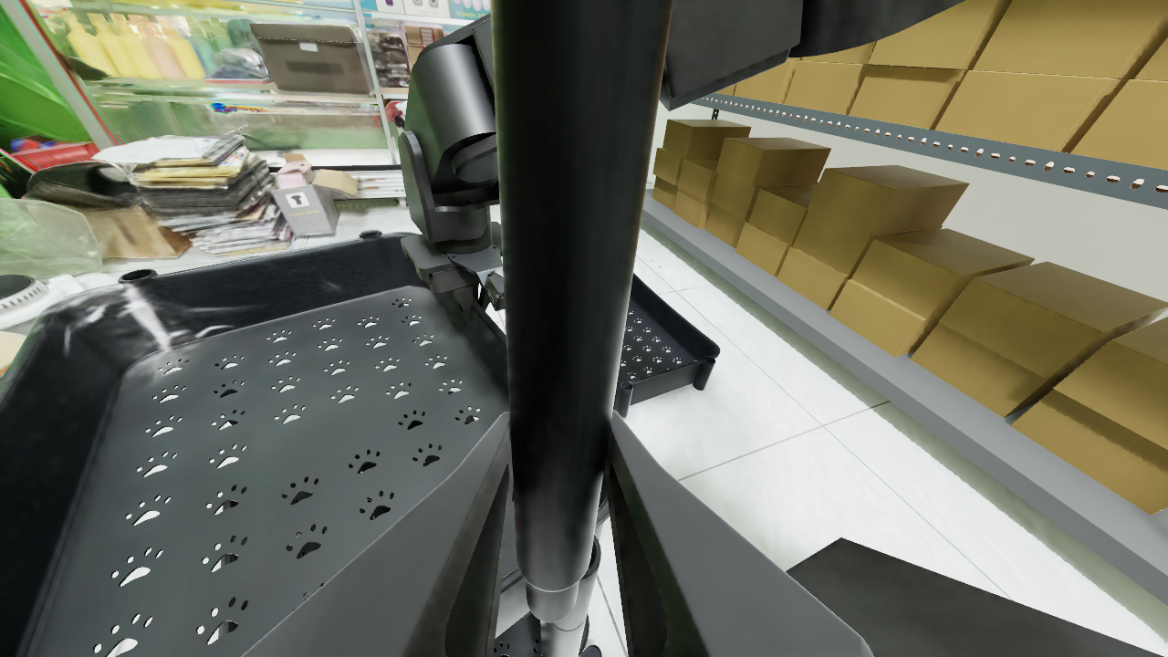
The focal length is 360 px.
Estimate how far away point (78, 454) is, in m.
0.300
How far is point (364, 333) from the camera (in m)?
0.460
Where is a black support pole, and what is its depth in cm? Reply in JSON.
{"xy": [608, 90], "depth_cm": 5.2}
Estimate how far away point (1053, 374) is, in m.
0.668
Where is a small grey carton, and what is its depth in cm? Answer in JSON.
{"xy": [299, 195], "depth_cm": 132.4}
